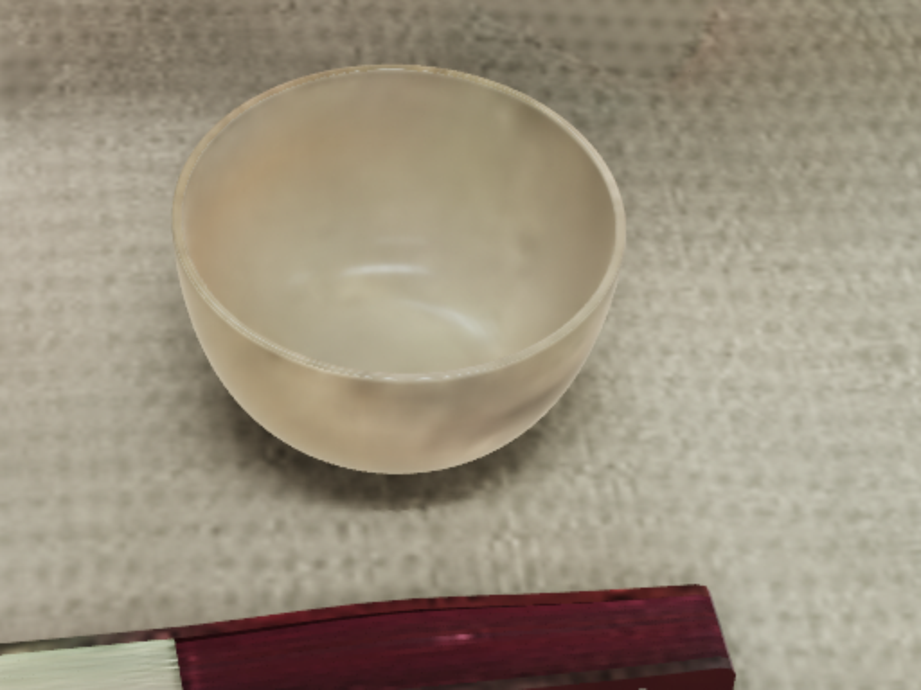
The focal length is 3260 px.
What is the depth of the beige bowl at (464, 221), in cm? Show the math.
Real size ~ 11.1 cm
Edges: (178, 269), (620, 269)
Size in the image = 620 - 178 = 442 px
Distance = focal length * real size / size in the image = 3260 * 11.1 / 442 = 81.9 cm
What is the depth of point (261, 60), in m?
0.97
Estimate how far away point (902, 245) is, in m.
0.93
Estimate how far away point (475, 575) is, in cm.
83.5
